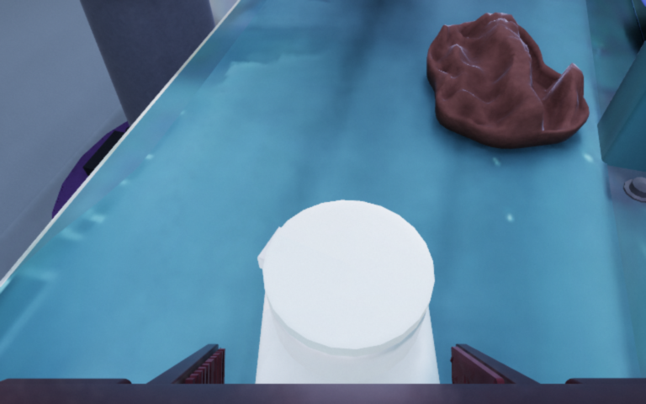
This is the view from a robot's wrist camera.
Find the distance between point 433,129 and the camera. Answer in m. 0.308 m
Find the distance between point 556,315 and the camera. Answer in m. 0.221 m
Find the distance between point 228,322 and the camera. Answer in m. 0.221 m
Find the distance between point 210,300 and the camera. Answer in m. 0.229 m
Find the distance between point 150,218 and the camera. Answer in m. 0.263 m
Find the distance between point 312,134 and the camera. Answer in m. 0.307 m
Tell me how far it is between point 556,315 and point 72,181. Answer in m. 0.893 m
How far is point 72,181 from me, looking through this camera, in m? 0.875 m
